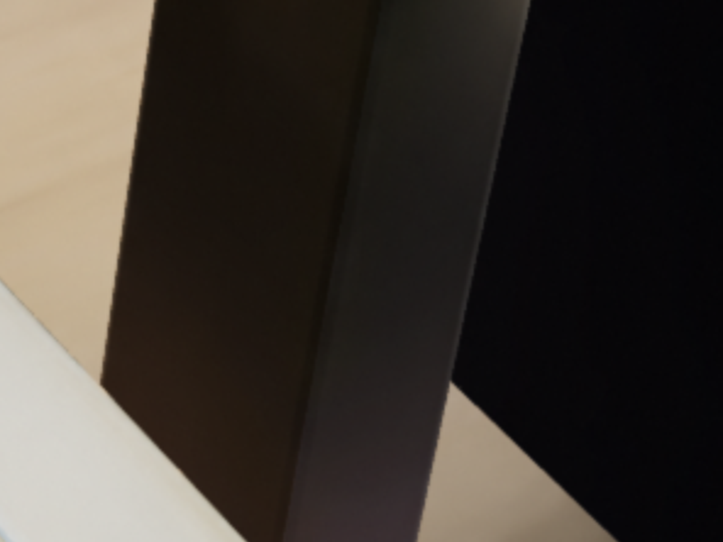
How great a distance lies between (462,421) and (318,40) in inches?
30.66

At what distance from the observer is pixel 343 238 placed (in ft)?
5.016

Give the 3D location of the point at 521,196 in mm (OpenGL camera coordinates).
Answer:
(63, 29, -2021)

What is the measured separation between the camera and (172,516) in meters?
0.934

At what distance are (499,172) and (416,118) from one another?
51.7cm

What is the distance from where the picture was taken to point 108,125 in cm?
237.0

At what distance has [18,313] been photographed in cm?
96.8

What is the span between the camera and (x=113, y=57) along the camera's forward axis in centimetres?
240.5

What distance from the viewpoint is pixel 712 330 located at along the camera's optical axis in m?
1.953

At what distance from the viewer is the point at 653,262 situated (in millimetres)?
1966

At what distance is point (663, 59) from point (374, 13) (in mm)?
457

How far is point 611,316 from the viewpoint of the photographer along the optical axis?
2003 millimetres

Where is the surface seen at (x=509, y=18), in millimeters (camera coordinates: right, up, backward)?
(44, 75, -1509)

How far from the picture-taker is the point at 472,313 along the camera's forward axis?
2.082 meters

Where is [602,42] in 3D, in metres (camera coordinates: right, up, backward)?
(0.091, 0.087, -1.938)

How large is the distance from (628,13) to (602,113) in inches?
2.11
